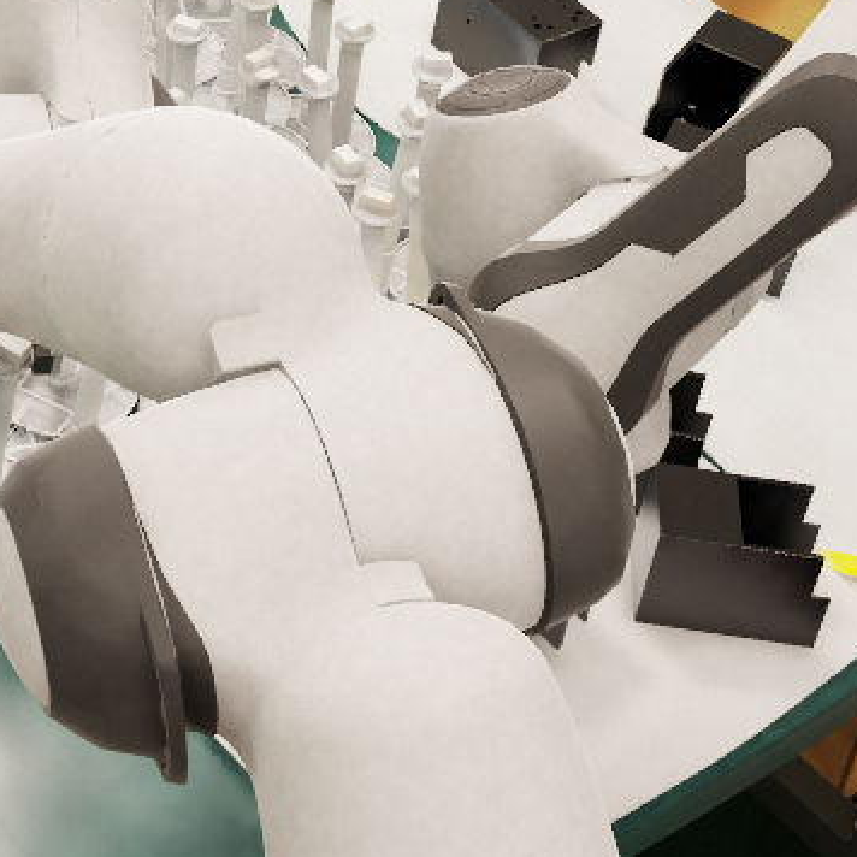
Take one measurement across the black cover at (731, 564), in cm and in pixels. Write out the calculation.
Actual size ≈ 9.6 cm
Endpoints: (721, 635), (745, 474)
Size in the image = √((745 − 721)² + (635 − 474)²) = 163 px
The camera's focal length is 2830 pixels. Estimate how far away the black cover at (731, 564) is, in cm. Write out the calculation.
Distance from the camera = focal length × actual size ÷ size in the image = 2830 × 9.6 ÷ 163 = 166.7 cm
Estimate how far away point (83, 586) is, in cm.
88.5
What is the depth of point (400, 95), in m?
2.09
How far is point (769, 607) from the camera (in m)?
1.67
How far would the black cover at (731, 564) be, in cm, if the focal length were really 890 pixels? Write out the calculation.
Distance from the camera = focal length × actual size ÷ size in the image = 890 × 9.6 ÷ 163 = 52.4 cm
